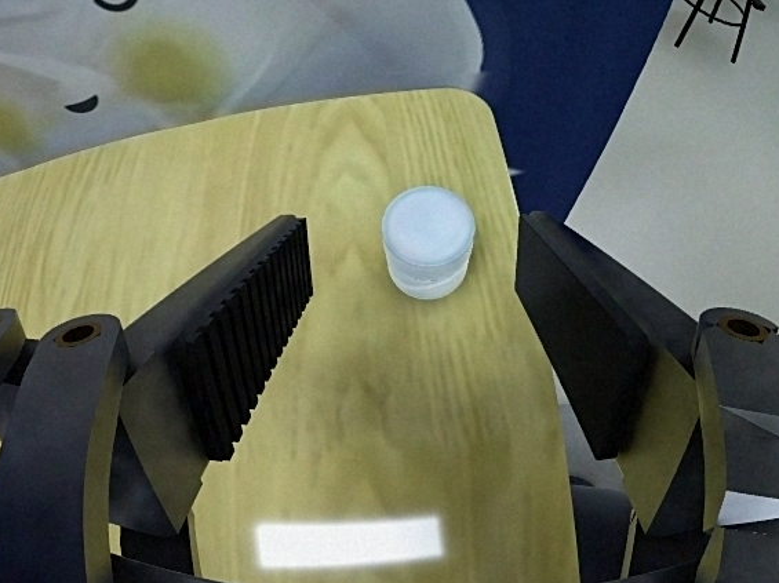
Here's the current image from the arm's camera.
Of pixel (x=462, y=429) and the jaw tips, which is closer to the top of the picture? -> The jaw tips are nearer the top of the picture than pixel (x=462, y=429).
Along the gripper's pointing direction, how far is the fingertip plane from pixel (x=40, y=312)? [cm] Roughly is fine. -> Around 5 centimetres to go.
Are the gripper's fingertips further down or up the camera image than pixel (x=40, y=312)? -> The gripper's fingertips are further up in the camera image.
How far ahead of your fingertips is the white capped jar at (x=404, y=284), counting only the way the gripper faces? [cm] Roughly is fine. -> About 5 centimetres, forward only.
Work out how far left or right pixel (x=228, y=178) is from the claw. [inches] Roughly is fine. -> Looks like 4 inches left.
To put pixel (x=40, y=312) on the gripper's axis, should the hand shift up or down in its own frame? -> Move down.
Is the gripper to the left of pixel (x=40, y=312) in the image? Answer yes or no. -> no
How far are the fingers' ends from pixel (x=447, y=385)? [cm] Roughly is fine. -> Around 7 centimetres to pixel (x=447, y=385).
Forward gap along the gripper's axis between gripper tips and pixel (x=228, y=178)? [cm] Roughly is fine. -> Looks like 10 centimetres.
